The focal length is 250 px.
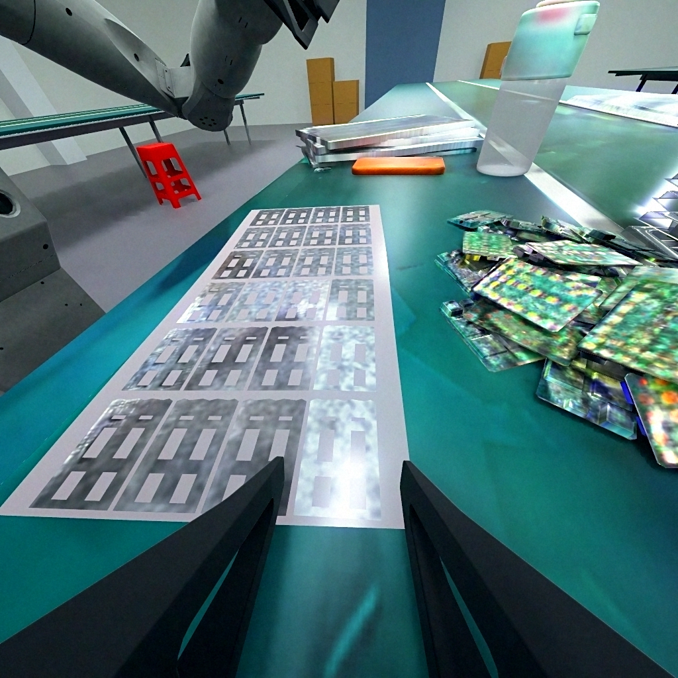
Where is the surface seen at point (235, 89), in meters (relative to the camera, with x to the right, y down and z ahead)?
(-0.209, -0.504, 0.499)

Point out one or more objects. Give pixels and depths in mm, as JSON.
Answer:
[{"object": "circuit board", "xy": [494, 250], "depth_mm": 217}, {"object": "water bottle", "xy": [568, 30], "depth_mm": 301}]

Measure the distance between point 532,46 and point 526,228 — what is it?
0.277 meters

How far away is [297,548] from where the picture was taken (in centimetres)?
10.1

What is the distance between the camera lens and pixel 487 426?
13.1 centimetres

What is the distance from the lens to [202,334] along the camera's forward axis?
187 mm

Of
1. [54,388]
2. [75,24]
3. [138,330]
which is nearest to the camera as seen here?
[54,388]

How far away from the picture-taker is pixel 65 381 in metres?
0.166

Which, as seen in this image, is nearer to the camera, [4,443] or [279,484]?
[279,484]

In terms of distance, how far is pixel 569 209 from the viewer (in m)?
0.317

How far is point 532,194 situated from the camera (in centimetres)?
35.9

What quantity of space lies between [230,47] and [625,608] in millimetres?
727

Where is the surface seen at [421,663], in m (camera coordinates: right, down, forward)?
(0.027, 0.105, 0.080)

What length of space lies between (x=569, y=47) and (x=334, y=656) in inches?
23.57

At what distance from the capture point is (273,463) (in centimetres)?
9.4

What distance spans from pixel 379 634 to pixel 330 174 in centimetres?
58.8

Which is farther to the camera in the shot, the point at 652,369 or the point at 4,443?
the point at 4,443

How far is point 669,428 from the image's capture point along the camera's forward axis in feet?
0.367
